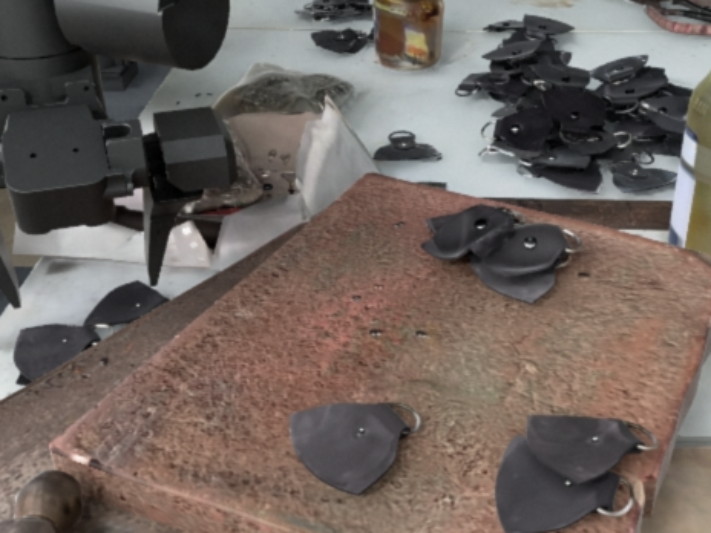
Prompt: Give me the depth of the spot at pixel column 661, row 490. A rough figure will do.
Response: I'd say 20 in.

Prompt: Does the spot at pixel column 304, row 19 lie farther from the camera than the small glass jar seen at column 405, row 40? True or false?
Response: true

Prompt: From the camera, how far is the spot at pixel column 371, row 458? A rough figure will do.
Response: Approximately 18 in.

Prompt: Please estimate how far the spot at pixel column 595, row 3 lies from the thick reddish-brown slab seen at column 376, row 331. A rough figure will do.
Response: Around 34 in, point to point.

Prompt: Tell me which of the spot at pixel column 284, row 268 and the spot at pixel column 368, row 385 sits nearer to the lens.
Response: I'd say the spot at pixel column 368, row 385.

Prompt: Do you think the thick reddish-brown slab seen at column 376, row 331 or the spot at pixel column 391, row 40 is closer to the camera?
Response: Looks like the thick reddish-brown slab seen at column 376, row 331.

